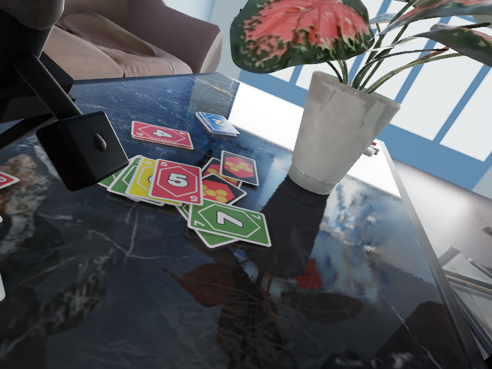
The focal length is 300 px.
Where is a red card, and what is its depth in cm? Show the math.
Pixel: (169, 179)
Edge pixels: (151, 177), (202, 187)
Apparent size = √((202 - 151)² + (187 - 177)²) = 52 px
True size ≈ 5.6 cm
Distance from the camera = focal length · true size / apparent size = 300 · 5.6 / 52 = 32.3 cm
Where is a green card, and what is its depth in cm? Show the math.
Pixel: (256, 233)
Edge pixels: (189, 211), (267, 229)
Apparent size = √((267 - 189)² + (229 - 211)²) = 80 px
True size ≈ 8.6 cm
Distance from the camera = focal length · true size / apparent size = 300 · 8.6 / 80 = 32.2 cm
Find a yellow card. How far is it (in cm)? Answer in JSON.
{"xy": [146, 168], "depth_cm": 34.2}
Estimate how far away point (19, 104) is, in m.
0.199
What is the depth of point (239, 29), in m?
0.301
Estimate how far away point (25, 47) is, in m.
0.174
